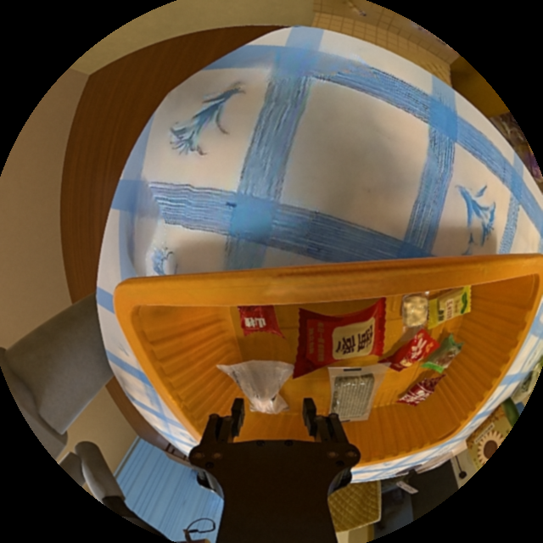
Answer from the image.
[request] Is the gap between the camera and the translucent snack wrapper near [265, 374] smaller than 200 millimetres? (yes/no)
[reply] Yes
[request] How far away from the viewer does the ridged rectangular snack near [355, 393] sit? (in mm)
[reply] 137
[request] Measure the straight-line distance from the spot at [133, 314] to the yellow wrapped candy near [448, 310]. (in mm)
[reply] 205
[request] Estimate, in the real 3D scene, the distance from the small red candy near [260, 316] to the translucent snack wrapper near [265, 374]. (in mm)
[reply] 48
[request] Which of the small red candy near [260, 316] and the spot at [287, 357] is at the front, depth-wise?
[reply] small red candy near [260, 316]
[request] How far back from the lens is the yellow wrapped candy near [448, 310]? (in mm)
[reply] 105
